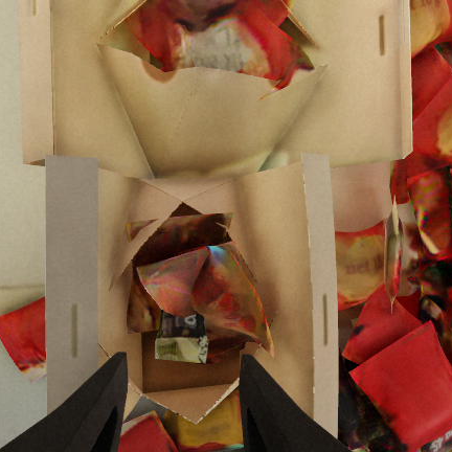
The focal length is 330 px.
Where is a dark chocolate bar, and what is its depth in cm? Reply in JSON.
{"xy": [188, 337], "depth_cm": 16.7}
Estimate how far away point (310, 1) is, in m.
0.184
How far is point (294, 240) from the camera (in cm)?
15.0
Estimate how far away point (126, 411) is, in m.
0.173
